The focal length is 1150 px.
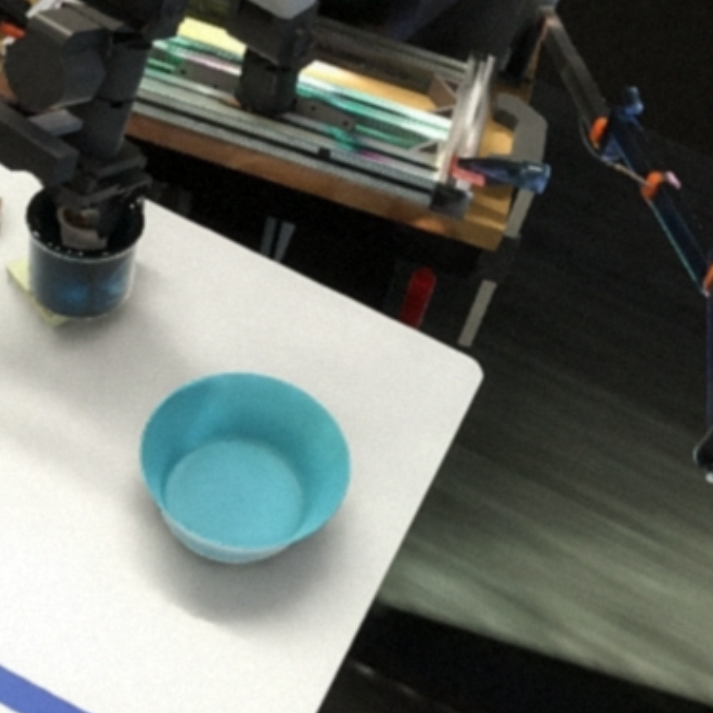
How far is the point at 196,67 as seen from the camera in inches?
49.40

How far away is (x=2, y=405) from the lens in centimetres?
103.8

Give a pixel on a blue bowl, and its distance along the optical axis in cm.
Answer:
[227,487], 102.6 cm

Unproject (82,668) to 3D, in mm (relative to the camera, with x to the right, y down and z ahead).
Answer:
(-203, 230, 904)

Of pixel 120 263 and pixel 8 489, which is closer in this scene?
pixel 8 489

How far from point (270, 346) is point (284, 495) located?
175mm

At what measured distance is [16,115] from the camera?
910 millimetres

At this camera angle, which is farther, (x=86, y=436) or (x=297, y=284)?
(x=297, y=284)

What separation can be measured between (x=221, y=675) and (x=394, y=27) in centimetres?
81.4

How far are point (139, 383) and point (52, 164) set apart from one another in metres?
0.27

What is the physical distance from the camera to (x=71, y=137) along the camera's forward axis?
3.138 feet

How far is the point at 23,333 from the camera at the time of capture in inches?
43.07

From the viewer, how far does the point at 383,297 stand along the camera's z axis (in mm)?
1997

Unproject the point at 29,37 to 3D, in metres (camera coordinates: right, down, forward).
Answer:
(-0.244, -0.239, 0.859)

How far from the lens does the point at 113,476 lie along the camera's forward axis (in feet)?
3.33

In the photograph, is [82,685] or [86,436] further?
[86,436]

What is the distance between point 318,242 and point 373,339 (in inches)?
35.15

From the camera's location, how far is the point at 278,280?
121.0 cm
